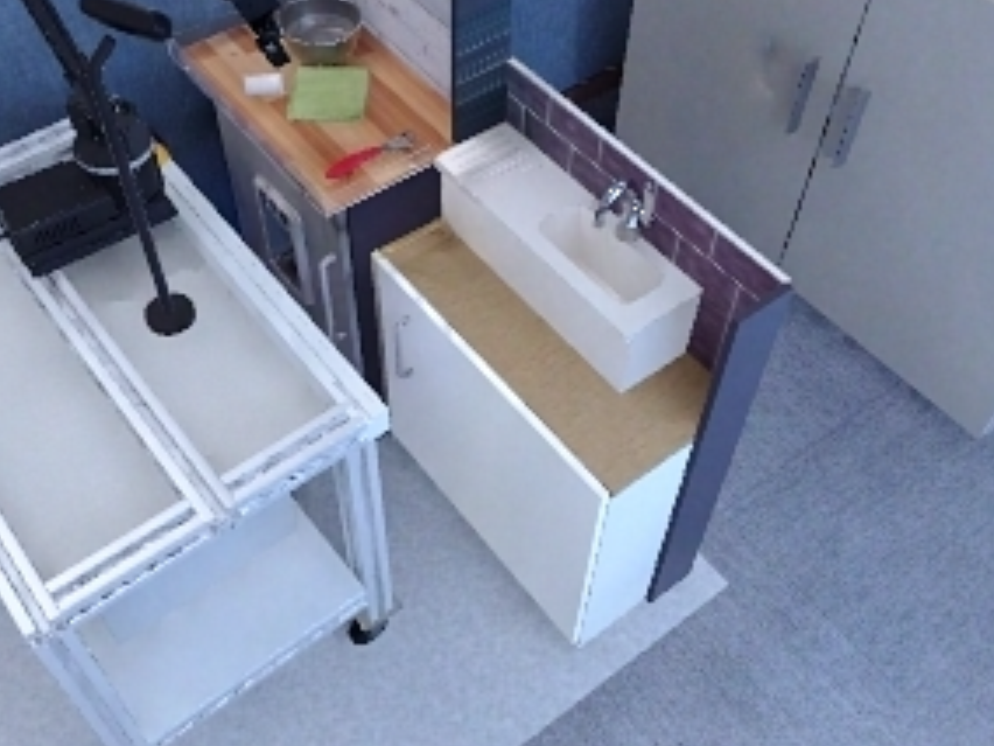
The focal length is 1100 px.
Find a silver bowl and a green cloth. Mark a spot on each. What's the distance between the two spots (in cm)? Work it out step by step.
Silver bowl: pixel (320, 15), depth: about 160.1 cm
Green cloth: pixel (334, 92), depth: about 151.1 cm
Offset in the image plane: about 13.7 cm
Depth offset = 160.1 - 151.1 = 9.0 cm
Straight-line distance = sqrt(offset in the image plane^2 + depth offset^2) = sqrt(13.7^2 + 9.0^2) = 16.4 cm
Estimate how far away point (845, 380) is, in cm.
192.2
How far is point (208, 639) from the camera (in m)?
1.42
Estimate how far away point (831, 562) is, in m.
1.70
